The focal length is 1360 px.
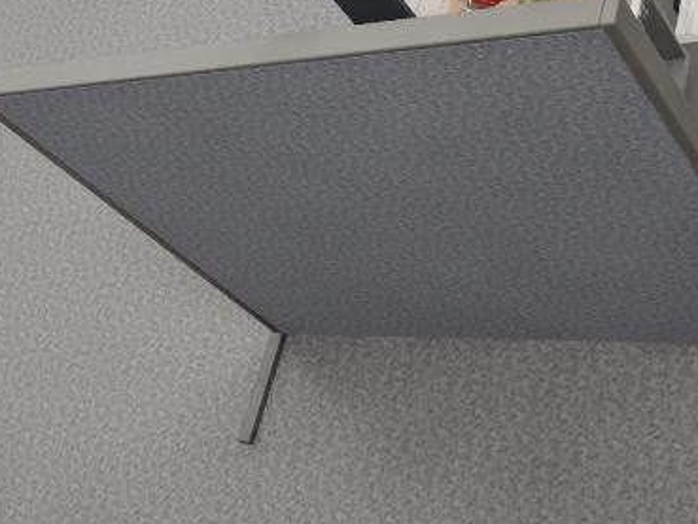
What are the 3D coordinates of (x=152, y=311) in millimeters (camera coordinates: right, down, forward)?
(-406, 100, 2840)

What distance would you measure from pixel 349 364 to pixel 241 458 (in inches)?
10.40

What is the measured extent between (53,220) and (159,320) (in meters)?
0.50

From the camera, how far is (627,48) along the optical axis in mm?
1457

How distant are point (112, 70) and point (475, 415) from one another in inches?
34.16

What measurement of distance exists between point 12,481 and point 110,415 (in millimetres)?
255

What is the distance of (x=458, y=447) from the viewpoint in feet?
7.50

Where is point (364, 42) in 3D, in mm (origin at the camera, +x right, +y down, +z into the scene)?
(18, -263, 1616)

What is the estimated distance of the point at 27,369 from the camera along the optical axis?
2.96 metres

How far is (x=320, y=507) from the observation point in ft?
7.81

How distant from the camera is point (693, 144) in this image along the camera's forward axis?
1.60 m

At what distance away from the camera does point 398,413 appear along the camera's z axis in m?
2.39

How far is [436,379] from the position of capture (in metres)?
2.38

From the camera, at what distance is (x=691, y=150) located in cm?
161.3

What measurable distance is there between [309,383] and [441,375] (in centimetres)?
27.9

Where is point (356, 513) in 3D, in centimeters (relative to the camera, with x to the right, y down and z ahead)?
(1.4, 42.5, 233.4)

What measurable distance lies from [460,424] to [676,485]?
0.40 m

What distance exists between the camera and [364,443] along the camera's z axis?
7.855ft
